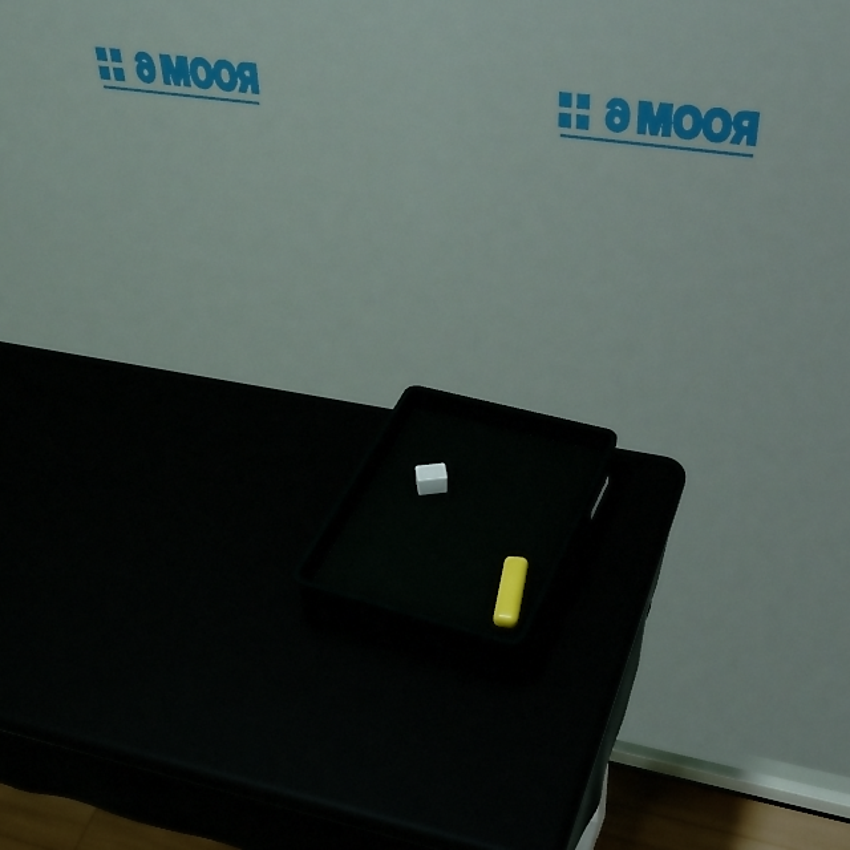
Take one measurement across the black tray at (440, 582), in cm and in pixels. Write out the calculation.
Physical size ≈ 31.5 cm
Edge pixels: (342, 491), (573, 561)
Size in pixels = √((573 - 342)² + (561 - 491)²) = 241 px
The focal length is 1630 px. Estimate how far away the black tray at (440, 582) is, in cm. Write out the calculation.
Distance from the camera = focal length · physical size / size in pixels = 1630 · 31.5 / 241 = 213.0 cm
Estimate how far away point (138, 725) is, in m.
2.039
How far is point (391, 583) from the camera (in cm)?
208.2
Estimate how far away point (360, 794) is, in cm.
192.3
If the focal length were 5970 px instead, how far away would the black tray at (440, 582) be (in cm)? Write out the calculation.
Distance from the camera = focal length · physical size / size in pixels = 5970 · 31.5 / 241 = 780.3 cm
